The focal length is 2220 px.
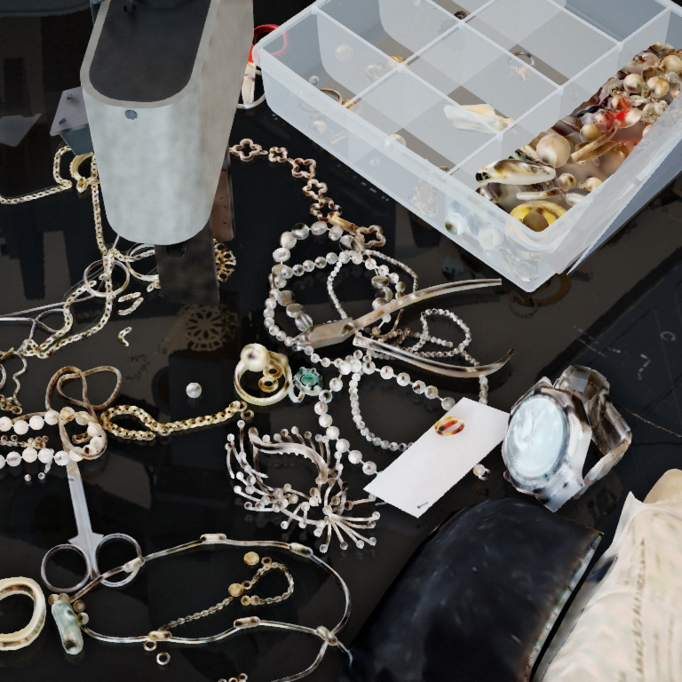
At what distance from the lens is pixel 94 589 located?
3.178 ft

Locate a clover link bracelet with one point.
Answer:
[333,216]

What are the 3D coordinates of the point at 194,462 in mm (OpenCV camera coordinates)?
(-67, 55, 1012)

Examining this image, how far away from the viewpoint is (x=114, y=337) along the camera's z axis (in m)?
1.058

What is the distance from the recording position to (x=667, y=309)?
42.09 inches

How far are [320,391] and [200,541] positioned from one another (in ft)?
0.327

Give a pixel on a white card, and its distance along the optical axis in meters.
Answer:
[444,462], 1.001 meters

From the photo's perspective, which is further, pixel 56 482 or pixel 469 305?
pixel 469 305

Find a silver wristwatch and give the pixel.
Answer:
(538, 460)

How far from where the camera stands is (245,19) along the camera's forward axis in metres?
0.985

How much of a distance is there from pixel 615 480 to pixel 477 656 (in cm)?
12.6

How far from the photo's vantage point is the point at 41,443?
101.3 cm

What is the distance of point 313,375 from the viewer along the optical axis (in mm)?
1037

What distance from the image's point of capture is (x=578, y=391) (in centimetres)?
103.0

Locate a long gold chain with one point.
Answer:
(93, 170)

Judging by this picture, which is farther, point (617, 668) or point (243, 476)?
point (243, 476)

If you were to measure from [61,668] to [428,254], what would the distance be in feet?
0.933

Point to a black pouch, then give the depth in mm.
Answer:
(503, 581), 937 mm

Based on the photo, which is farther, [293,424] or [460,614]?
[293,424]

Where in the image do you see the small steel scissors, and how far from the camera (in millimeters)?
[86,539], 982 millimeters

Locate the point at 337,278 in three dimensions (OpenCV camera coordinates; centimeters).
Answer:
(-0.2, -3.0, 108.2)

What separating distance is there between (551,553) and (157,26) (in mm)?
275

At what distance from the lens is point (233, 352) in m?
1.053
